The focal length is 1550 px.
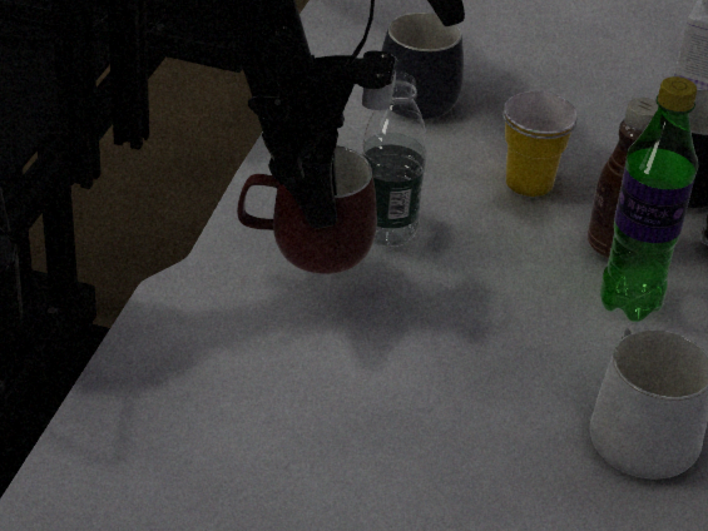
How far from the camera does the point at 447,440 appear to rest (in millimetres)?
1298

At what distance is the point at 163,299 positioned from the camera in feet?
4.64

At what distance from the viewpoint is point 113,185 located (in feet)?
9.16

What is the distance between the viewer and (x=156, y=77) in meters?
3.08

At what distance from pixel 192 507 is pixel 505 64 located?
748 mm

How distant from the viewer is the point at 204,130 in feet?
9.65

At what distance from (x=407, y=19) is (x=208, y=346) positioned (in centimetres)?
48.6

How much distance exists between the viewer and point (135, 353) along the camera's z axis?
135.7cm

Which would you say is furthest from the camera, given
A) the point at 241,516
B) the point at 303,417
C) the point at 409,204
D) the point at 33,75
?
the point at 33,75

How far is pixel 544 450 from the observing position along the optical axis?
51.02 inches

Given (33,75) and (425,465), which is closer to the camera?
(425,465)

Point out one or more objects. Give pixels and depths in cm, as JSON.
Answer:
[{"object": "white mug", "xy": [642, 441], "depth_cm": 124.9}, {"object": "green soda bottle", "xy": [644, 195], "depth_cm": 133.6}, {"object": "yellow cup", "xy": [531, 167], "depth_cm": 154.4}]

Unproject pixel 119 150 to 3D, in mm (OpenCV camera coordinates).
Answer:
(-435, -213, 2876)

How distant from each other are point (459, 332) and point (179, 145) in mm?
1579

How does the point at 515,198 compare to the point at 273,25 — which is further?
the point at 515,198

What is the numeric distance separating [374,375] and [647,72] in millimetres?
612

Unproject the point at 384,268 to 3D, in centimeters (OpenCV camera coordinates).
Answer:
(2.8, 0.3, 146.9)

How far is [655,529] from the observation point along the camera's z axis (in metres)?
1.24
